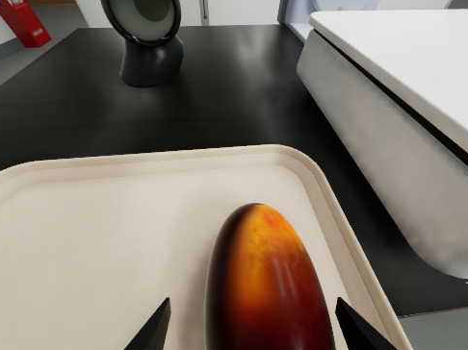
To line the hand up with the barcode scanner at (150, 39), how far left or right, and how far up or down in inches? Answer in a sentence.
The offset is 5.2in left and 7.7in up.
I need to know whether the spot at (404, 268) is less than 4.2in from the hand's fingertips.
nope
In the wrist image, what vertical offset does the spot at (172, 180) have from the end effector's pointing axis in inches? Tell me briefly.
Should be 1.0in up.
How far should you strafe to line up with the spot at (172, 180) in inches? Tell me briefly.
Something like 2.9in left.
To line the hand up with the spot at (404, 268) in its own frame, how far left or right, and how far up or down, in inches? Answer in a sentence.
The alignment correction needed for the spot at (404, 268) in the tool frame is 5.0in right and 1.0in down.
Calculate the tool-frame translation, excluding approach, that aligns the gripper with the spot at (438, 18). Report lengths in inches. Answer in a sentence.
Move 10.2in right and 8.4in up to align with the spot at (438, 18).
